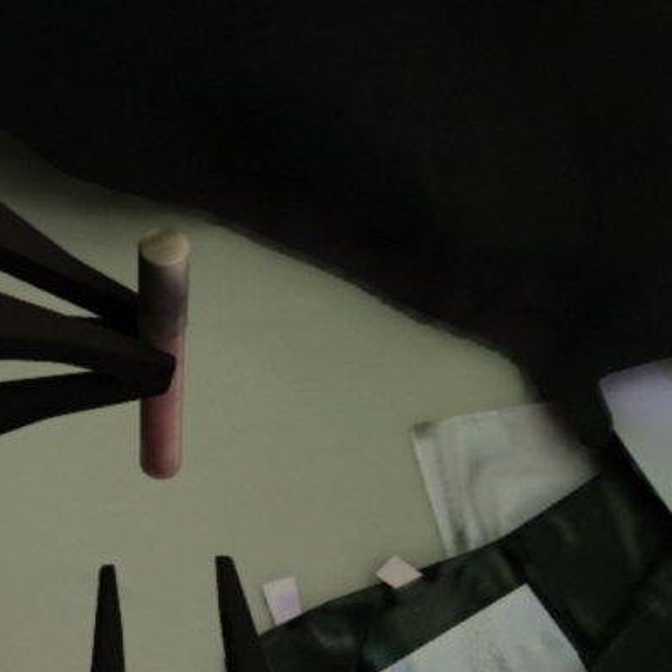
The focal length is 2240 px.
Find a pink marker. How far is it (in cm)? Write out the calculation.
Pixel: (159, 425)
Opposite edges: (139, 404), (182, 404)
Apparent size = 182 − 139 = 43 px
True size ≈ 1.2 cm
Depth = focal length × true size ÷ apparent size = 2240 × 1.2 ÷ 43 = 62.5 cm
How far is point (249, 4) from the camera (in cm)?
90.3
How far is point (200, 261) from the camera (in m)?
0.919
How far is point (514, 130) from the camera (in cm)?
90.8
